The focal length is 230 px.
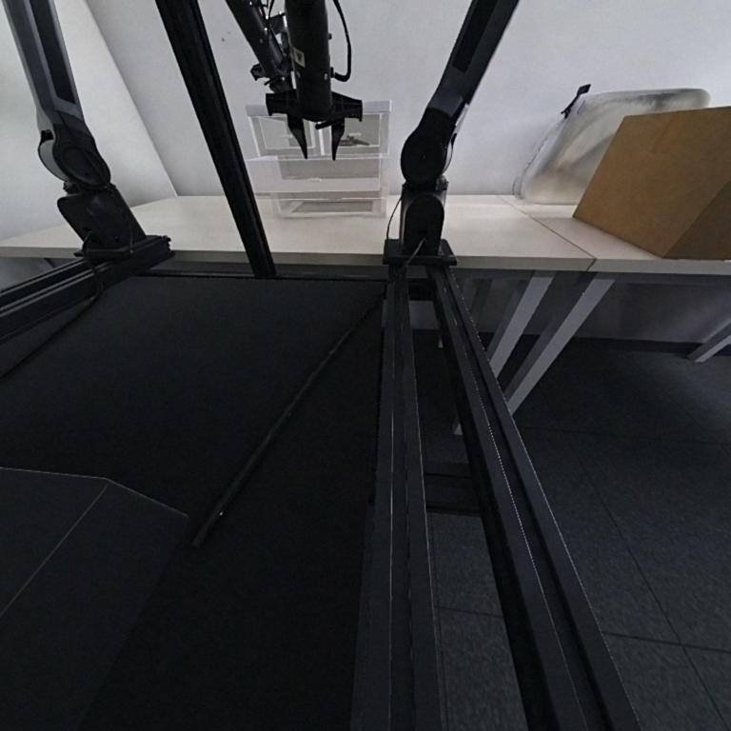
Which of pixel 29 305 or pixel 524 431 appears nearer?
pixel 29 305

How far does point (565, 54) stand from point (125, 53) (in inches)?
56.10

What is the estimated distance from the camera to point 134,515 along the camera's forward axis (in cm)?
11.7

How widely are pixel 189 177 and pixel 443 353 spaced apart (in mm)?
1489

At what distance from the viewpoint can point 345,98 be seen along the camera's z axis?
40.7 cm

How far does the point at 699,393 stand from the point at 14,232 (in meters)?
2.689

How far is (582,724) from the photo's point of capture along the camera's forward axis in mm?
85

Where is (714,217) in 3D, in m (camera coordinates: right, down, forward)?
(0.587, -0.249, 0.388)

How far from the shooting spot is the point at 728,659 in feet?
1.850

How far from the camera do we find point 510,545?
0.122m

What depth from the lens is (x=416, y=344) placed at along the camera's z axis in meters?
1.444

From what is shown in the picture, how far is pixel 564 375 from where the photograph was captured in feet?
4.049

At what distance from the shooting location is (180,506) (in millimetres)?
159

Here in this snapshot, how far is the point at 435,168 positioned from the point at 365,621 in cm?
78.4

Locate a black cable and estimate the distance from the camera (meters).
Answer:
(262,448), 0.182 meters

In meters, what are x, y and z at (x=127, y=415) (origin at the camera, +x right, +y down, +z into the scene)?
(-0.221, 0.046, 0.214)

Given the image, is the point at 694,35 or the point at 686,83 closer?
the point at 694,35

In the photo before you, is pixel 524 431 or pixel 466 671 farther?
pixel 524 431
